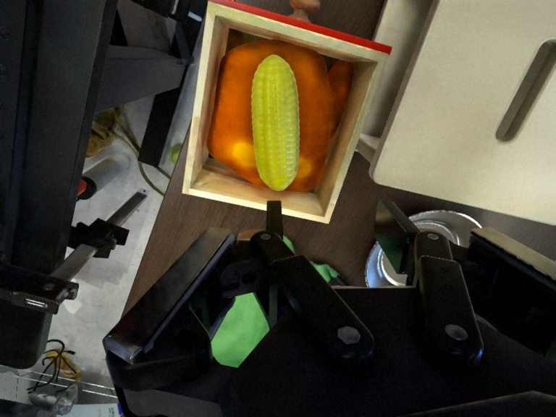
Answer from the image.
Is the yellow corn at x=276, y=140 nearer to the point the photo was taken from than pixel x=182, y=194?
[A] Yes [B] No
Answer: A
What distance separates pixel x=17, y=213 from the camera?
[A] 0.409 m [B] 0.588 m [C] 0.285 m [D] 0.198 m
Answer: C
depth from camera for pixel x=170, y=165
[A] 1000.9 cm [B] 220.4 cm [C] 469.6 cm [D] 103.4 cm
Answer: D
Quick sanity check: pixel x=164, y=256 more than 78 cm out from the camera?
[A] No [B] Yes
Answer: A
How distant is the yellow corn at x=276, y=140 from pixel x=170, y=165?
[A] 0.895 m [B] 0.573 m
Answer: A
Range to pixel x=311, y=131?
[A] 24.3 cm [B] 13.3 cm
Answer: A
